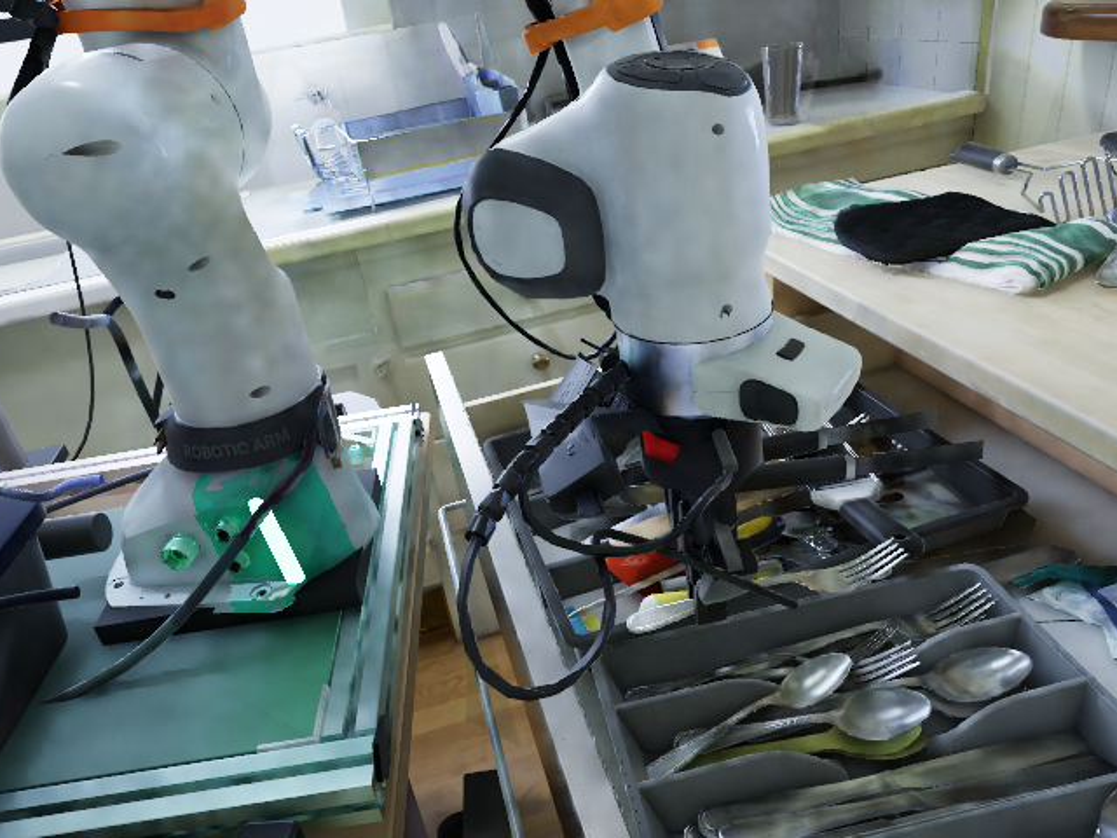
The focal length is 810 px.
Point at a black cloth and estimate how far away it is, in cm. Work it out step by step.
Pixel: (932, 220)
Edge pixels: (839, 241), (1019, 213)
Span in pixels = √((1019 - 839)² + (241 - 213)²) = 182 px
True span ≈ 17.1 cm
Distance from the camera = focal length · true span / span in pixels = 810 · 17.1 / 182 = 76.1 cm
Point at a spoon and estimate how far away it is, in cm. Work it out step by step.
Pixel: (870, 720)
Edge pixels: (735, 725), (931, 709)
Span in pixels = √((931 - 735)² + (725 - 709)²) = 197 px
True span ≈ 12.4 cm
Distance from the camera = focal length · true span / span in pixels = 810 · 12.4 / 197 = 51.0 cm
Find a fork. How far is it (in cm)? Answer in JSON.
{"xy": [821, 583], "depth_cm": 56.5}
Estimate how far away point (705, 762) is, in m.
0.537
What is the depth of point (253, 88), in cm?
56.7
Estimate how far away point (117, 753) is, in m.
0.534
